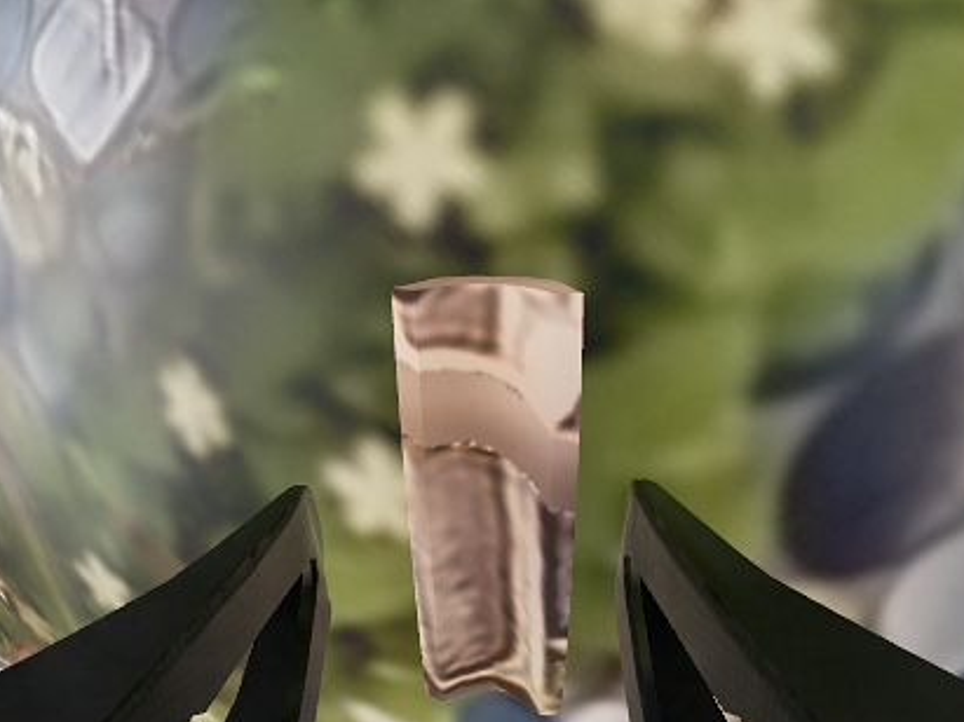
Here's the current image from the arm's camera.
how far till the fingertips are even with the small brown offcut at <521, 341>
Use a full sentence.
The forward distance from the fingertips along the gripper's axis to the small brown offcut at <521, 341> is 1.6cm.
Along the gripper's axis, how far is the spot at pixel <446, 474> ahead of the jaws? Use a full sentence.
Along the gripper's pointing direction, the spot at pixel <446, 474> lies ahead of the fingertips by 1.2cm.
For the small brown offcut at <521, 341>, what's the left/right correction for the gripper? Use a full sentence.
Laterally, the small brown offcut at <521, 341> lies away from the gripper tips by 0.9cm to the right.
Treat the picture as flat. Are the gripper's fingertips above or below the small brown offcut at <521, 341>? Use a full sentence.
In the picture, the gripper's fingertips are below the small brown offcut at <521, 341>.
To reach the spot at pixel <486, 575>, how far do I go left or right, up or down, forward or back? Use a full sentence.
In the tool frame, the spot at pixel <486, 575> is offset from the fingertips by 0.4cm to the right, 2.4cm down and 0.8cm forward.
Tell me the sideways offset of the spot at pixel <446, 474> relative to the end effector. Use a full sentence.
The side-to-side move that centers the gripper on the spot at pixel <446, 474> is 0.3cm to the left.
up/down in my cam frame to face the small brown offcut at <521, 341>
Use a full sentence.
Seen from the hand camera, aiming at the small brown offcut at <521, 341> calls for a shift up.
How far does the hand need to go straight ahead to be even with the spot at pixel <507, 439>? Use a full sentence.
Along the gripper's pointing direction, the spot at pixel <507, 439> lies ahead of the fingertips by 1.4cm.
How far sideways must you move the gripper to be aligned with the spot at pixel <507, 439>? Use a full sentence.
The arm's lateral step to align the jaws with the spot at pixel <507, 439> is 0.7cm to the right.
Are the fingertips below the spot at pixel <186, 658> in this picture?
No.
